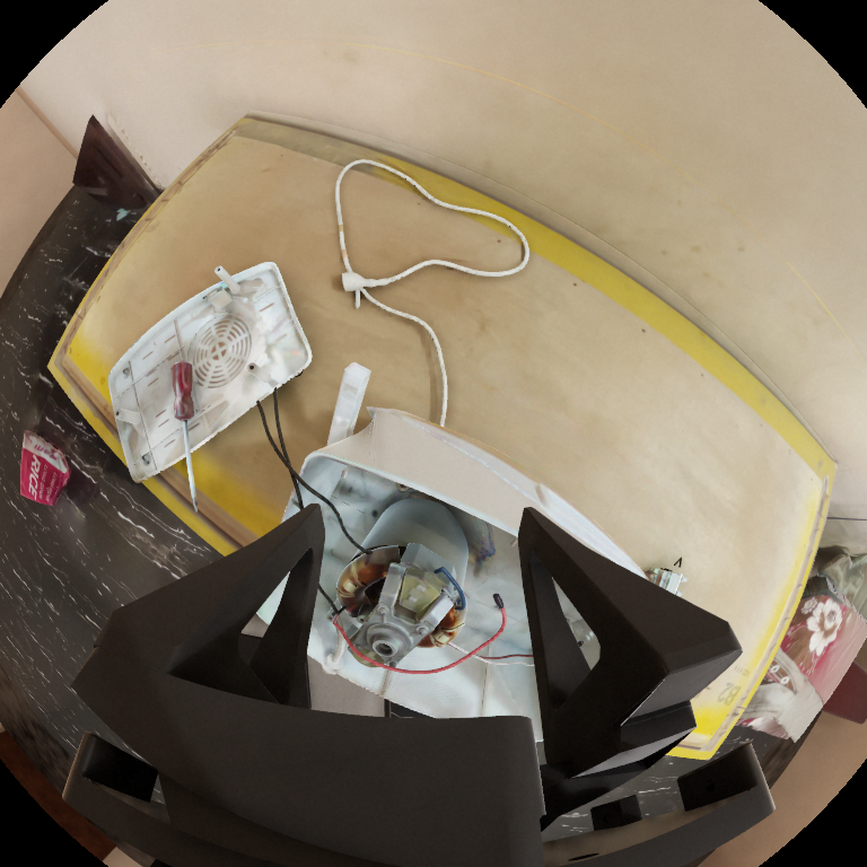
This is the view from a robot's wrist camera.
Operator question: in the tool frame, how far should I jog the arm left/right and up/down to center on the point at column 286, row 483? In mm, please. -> Left 125 millimeters, then down 108 millimeters.
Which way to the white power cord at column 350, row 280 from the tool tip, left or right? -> Left.
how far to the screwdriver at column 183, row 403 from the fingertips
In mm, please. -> About 277 millimeters.
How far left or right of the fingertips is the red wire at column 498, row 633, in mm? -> Right 37 millimeters.
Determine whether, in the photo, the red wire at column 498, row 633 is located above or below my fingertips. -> Below.
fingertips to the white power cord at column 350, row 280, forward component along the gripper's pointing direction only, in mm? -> About 261 millimeters.
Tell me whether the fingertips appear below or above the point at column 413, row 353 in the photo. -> Below.
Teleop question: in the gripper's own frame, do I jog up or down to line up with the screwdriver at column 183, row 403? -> Down.
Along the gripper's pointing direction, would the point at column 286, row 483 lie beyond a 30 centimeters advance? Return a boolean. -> False
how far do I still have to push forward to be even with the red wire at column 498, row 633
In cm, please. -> About 0.8 centimeters.
